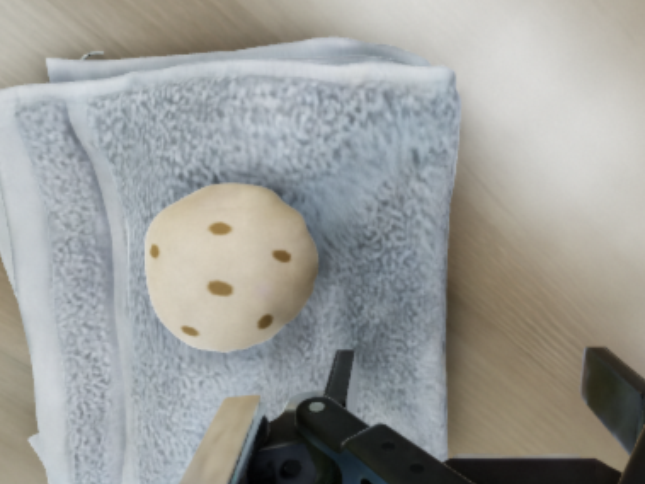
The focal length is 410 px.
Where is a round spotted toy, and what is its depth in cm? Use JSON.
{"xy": [216, 258], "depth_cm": 11.1}
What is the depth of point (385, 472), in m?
0.081
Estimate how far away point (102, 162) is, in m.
0.150
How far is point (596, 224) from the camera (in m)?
0.166
